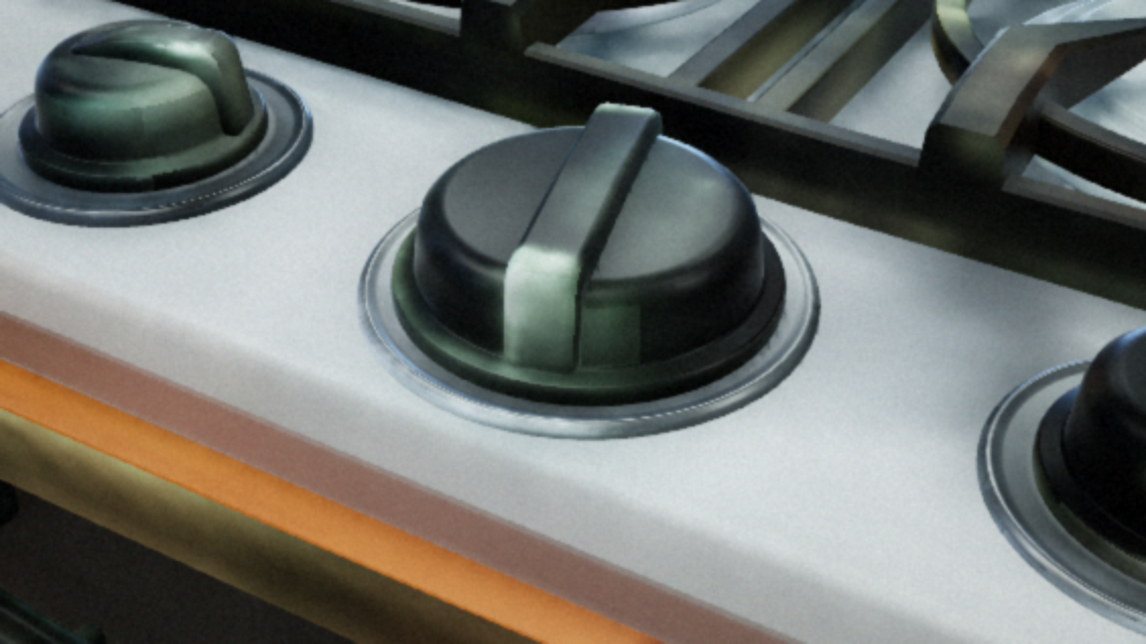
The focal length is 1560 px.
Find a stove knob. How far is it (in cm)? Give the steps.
Location: (131, 74)
Opposite edges: (32, 105), (266, 105)
Span in the image = 266 − 32 = 234 px
True span ≈ 3.4 cm
Distance = focal length × true span / span in the image = 1560 × 3.4 / 234 = 22.7 cm
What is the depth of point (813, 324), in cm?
20.7
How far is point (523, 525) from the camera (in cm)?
18.0
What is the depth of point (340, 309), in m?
0.208
